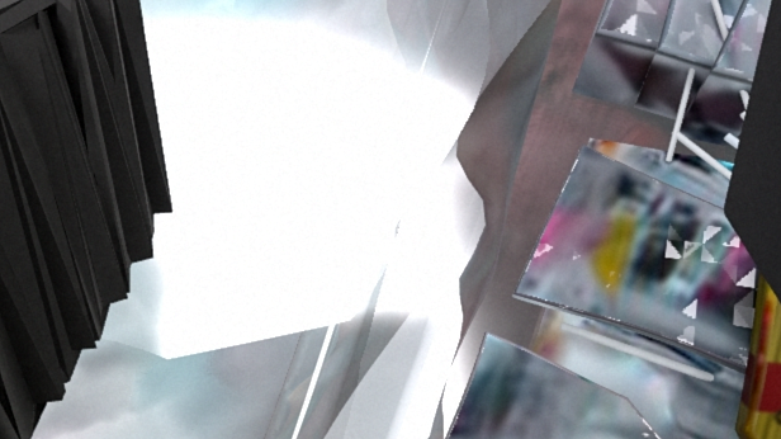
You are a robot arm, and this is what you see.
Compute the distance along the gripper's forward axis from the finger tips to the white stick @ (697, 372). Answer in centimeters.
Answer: 13.7 cm.
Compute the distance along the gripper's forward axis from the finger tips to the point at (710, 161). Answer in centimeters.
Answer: 18.8 cm.
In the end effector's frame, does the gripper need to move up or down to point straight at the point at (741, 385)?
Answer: Down.
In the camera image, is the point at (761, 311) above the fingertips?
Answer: No.
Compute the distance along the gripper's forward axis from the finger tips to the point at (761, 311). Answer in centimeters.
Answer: 13.5 cm.
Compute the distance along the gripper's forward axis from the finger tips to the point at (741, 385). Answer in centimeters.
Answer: 13.1 cm.
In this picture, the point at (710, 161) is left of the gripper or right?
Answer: Right.
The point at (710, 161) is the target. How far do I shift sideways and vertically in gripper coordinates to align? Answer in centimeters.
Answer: Right by 10.2 cm and down by 10.1 cm.
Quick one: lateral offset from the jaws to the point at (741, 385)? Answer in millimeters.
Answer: Right by 106 mm.
